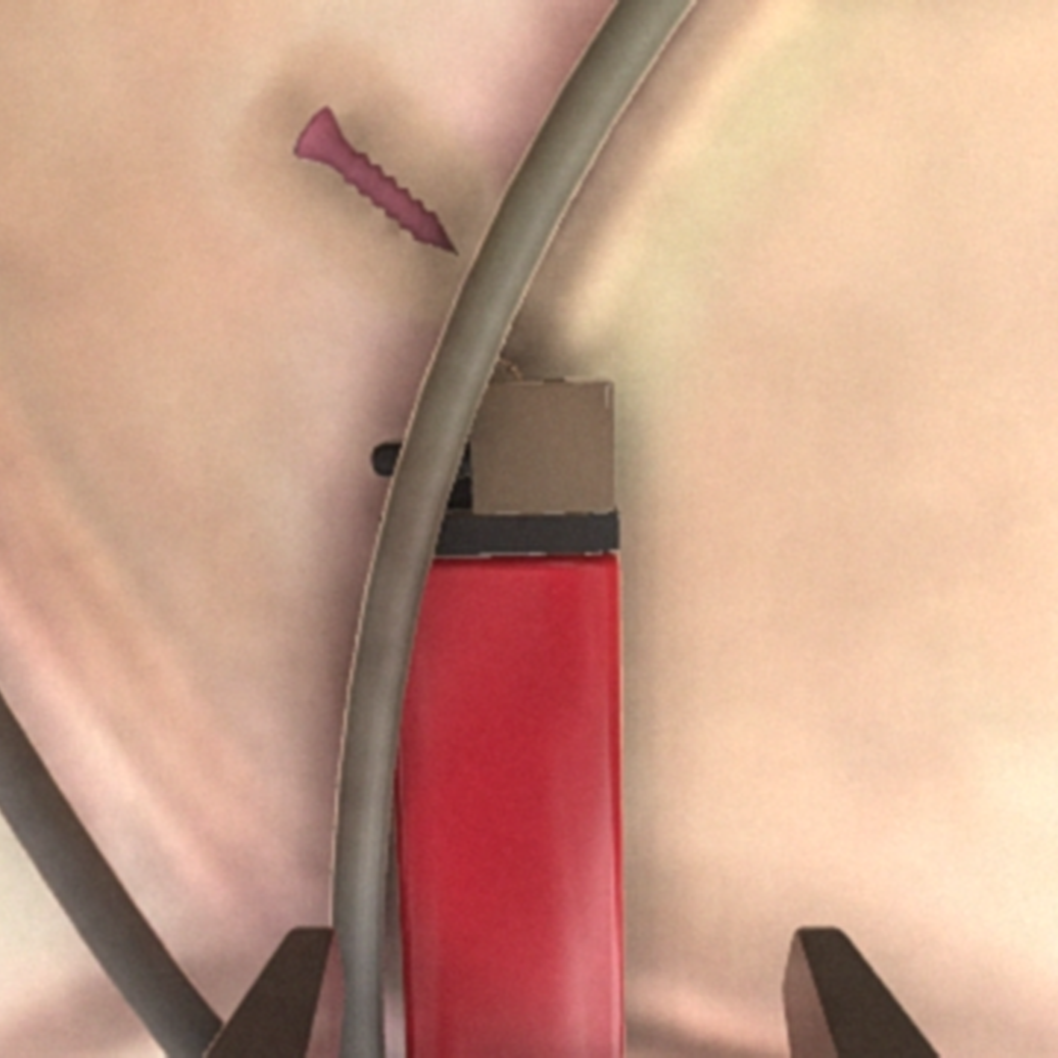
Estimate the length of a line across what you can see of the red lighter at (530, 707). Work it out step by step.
Physical size ≈ 2.2 cm
Opposite edges: (403, 709), (622, 707)
Size in the image = sqrt((622 - 403)^2 + (709 - 707)^2) = 219 px
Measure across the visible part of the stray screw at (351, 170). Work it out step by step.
Physical size ≈ 1.5 cm
Opposite edges: (305, 125), (424, 243)
Size in the image = sqrt((424 - 305)^2 + (243 - 125)^2) = 168 px
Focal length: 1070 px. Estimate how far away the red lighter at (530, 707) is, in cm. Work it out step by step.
Depth = focal length * physical size / size in the image = 1070 * 2.2 / 219 = 10.7 cm
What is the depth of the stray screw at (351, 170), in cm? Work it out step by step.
Depth = focal length * physical size / size in the image = 1070 * 1.5 / 168 = 9.6 cm
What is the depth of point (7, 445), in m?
0.114
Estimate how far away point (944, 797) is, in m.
0.118
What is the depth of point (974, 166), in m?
0.107
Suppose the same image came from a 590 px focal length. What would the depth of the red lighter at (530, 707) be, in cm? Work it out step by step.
Depth = focal length * physical size / size in the image = 590 * 2.2 / 219 = 5.9 cm
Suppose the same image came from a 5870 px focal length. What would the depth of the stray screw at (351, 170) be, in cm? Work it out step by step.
Depth = focal length * physical size / size in the image = 5870 * 1.5 / 168 = 52.4 cm
